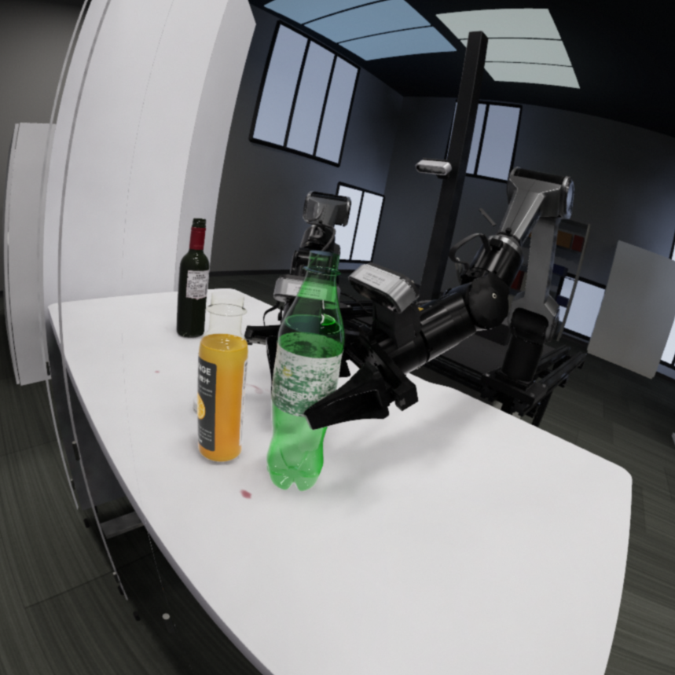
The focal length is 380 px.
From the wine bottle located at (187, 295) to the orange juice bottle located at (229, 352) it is 41 cm.
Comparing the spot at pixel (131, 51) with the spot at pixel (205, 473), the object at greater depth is the spot at pixel (131, 51).
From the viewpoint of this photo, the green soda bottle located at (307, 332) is 31 cm away.
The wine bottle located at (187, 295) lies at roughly 70 cm from the camera.
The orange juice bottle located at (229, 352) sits 35 cm from the camera.
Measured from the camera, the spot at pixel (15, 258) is 140 cm away.
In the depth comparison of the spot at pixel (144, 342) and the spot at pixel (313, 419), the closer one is the spot at pixel (313, 419).
